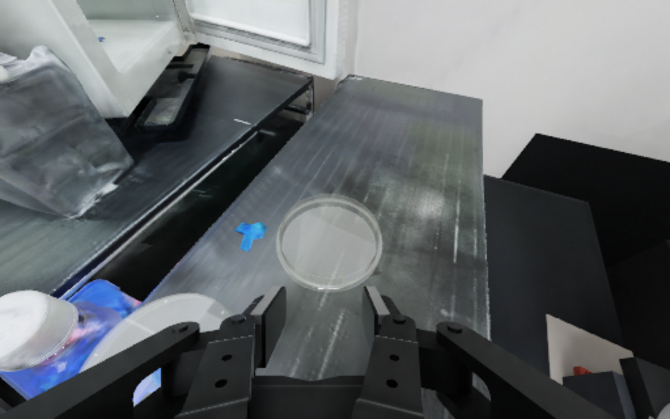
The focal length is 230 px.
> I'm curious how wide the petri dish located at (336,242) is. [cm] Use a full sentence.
The petri dish located at (336,242) has a width of 9.1 centimetres.
